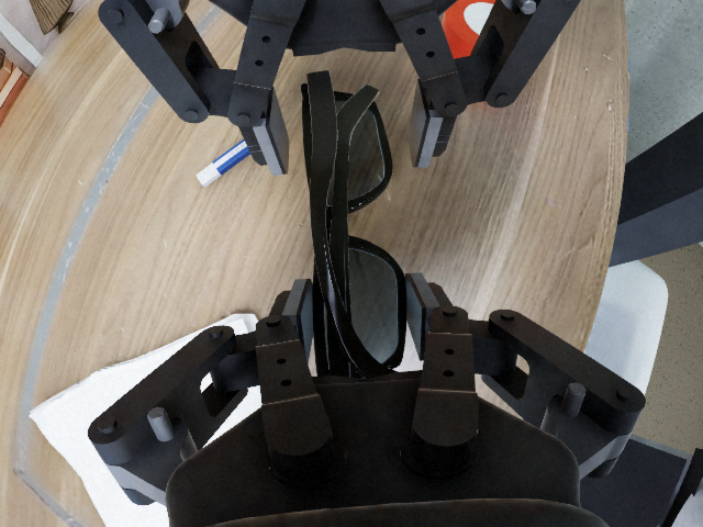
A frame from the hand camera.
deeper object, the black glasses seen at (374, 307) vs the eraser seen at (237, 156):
The eraser.
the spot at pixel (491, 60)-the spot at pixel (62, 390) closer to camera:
The spot at pixel (491, 60).
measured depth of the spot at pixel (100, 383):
23.5 centimetres.
